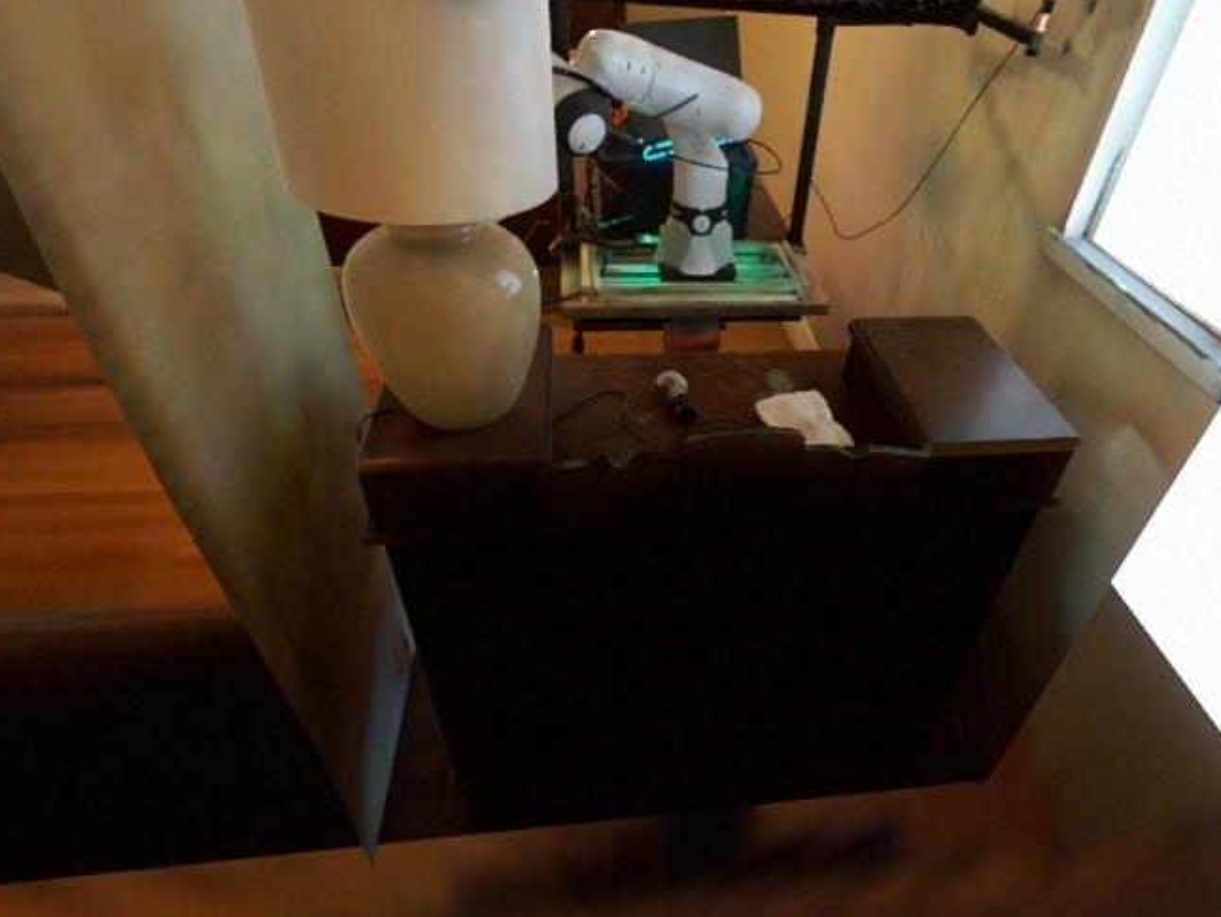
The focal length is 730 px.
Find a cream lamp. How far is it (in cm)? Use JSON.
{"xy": [467, 118], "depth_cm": 69.1}
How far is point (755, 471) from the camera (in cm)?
99.8
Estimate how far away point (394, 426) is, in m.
0.974
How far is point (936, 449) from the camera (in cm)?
103.1
